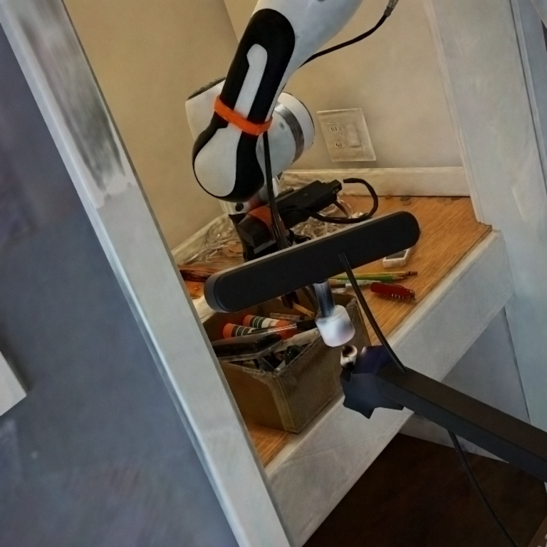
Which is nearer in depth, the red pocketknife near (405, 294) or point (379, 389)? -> point (379, 389)
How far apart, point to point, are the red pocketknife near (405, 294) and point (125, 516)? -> 0.683 meters
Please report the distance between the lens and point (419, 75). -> 1.546 meters
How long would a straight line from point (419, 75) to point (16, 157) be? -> 1.054 meters
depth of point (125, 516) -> 0.777 meters
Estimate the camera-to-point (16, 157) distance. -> 0.663 meters
